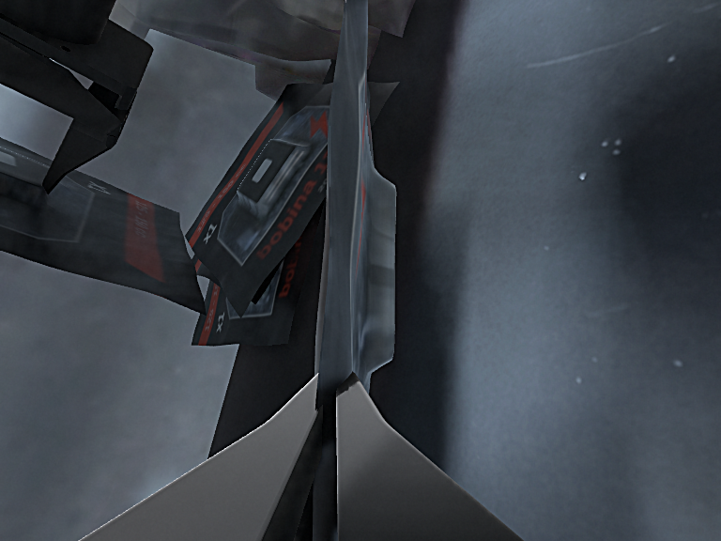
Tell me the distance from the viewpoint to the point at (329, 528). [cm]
8.5 cm
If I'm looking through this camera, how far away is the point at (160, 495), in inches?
1.9 in
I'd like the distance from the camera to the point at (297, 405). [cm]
7.8 cm
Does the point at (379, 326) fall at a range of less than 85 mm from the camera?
no
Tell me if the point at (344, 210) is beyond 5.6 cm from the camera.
yes
